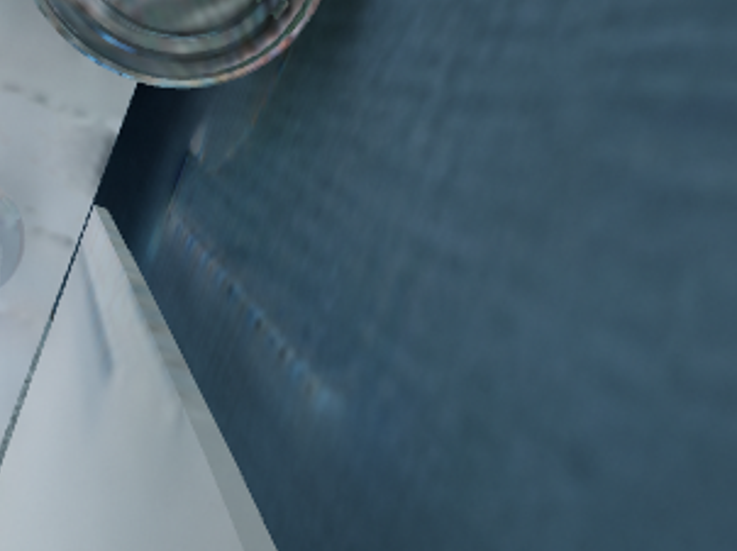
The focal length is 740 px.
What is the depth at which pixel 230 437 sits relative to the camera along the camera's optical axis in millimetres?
163

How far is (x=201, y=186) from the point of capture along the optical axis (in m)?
0.231

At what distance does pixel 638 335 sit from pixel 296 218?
94 mm

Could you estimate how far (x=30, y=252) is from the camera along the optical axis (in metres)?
0.216

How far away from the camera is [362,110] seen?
14.8 cm

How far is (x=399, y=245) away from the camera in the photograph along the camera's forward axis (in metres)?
0.125

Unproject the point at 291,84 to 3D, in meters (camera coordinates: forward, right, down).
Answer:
(0.186, -0.020, -0.050)

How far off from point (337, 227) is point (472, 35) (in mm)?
45

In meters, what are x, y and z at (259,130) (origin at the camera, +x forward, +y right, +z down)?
(0.197, -0.030, -0.040)

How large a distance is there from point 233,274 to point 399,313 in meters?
0.077

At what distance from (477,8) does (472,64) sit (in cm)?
1.1

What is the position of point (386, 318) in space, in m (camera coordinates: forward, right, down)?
(0.123, 0.002, 0.006)

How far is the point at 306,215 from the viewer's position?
0.519ft

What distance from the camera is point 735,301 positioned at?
73 mm

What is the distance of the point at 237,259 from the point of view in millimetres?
186

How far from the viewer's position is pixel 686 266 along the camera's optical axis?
0.078m
